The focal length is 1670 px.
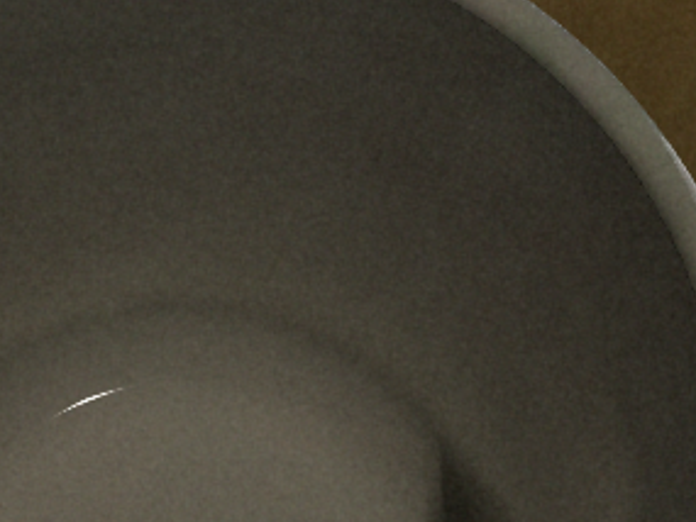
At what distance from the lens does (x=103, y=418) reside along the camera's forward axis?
193mm

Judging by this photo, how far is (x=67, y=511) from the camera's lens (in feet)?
0.62

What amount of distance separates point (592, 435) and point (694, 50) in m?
0.12

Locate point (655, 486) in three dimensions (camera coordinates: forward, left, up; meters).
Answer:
(0.119, -0.021, -0.016)

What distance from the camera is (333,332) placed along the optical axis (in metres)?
0.19

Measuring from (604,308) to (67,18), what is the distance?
0.153 ft

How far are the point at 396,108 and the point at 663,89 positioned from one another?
121 millimetres

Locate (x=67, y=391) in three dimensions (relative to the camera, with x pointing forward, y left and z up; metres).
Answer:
(0.193, 0.033, -0.015)

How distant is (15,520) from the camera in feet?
0.62

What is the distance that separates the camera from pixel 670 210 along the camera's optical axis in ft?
0.37

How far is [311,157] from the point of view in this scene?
0.488 feet

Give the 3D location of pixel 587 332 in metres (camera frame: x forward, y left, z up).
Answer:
(0.130, -0.018, -0.006)

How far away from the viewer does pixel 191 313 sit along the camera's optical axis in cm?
19.2

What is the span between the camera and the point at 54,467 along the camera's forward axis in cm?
19.1

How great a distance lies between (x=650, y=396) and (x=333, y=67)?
0.04 m

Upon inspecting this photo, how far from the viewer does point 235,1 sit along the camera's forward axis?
12.8cm
